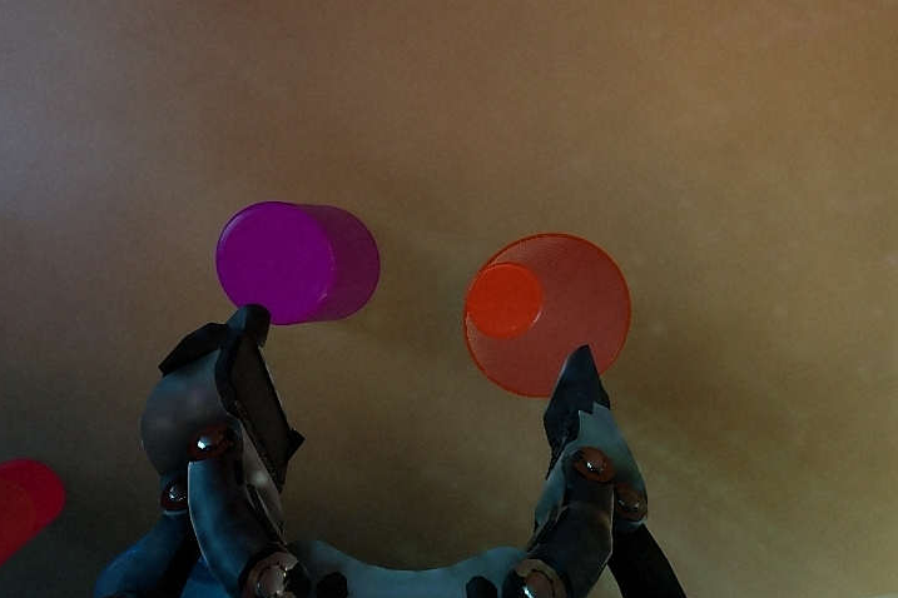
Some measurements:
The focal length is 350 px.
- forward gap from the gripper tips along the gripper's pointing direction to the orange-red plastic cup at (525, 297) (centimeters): 9.9
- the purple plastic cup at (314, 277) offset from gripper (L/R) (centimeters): left: 4.8
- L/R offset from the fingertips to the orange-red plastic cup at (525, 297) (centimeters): right: 7.1
